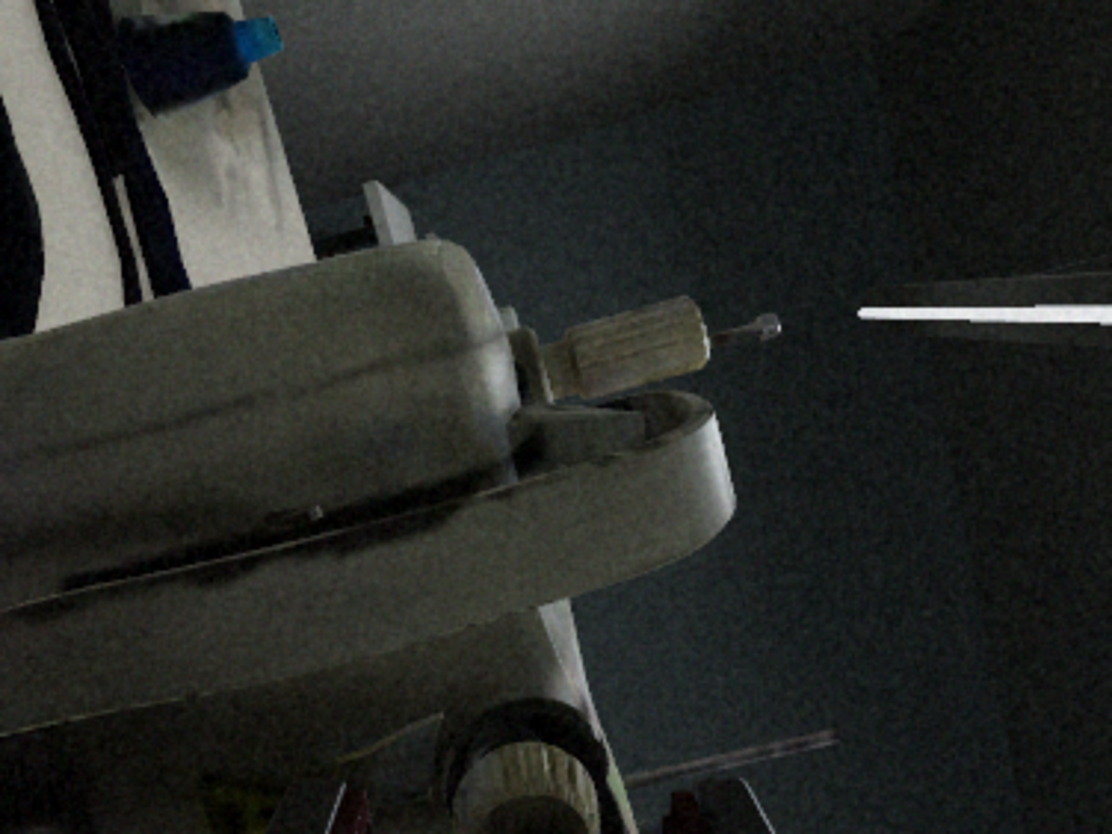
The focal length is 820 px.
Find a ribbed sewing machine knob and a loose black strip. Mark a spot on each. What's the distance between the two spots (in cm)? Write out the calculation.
Ribbed sewing machine knob: pixel (607, 344), depth ≈ 13.8 cm
Loose black strip: pixel (102, 161), depth ≈ 50.1 cm
Difference in the image plane ≈ 30.5 cm
Depth difference = 50.1 - 13.8 = 36.3 cm
Straight-line distance = √(difference in the image plane² + depth difference²) = √(30.5² + 36.3²) = 47.4 cm
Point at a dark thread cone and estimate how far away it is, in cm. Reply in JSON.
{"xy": [164, 78], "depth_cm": 58.8}
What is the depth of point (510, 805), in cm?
8.1
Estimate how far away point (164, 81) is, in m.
0.589
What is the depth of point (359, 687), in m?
0.099
